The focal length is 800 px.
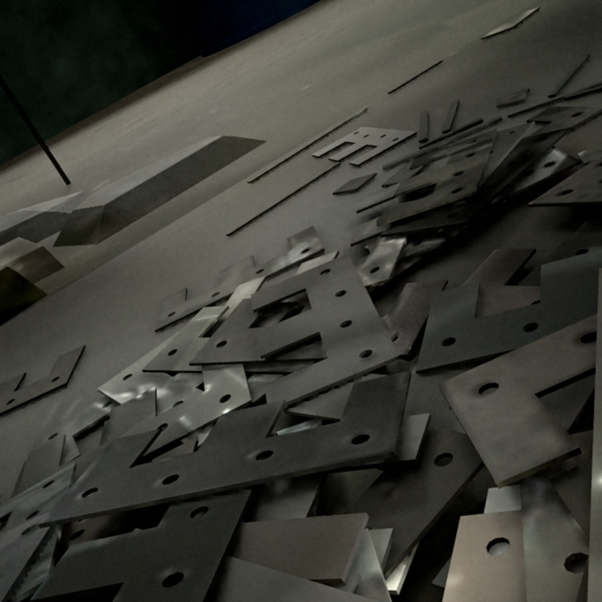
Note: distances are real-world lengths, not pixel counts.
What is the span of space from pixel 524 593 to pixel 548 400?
0.261 ft

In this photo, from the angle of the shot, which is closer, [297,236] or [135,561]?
[135,561]

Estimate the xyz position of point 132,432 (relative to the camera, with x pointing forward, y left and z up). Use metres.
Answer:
(0.319, 0.067, -0.052)

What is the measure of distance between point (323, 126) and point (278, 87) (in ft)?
1.508

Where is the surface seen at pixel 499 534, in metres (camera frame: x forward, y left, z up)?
(0.170, -0.042, -0.049)

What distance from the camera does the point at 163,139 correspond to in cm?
127.9

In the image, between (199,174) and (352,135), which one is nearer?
(352,135)

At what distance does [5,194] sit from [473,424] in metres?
1.690

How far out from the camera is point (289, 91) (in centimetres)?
111.2

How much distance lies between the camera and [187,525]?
19.5cm

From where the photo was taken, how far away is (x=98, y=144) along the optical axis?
1750 millimetres

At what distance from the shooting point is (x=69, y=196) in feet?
3.698

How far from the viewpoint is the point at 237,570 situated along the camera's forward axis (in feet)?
0.570

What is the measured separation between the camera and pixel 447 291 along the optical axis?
0.296m

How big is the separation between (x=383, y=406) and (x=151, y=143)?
115.4 centimetres

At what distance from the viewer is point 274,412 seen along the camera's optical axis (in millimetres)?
240

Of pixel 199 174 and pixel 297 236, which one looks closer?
pixel 297 236
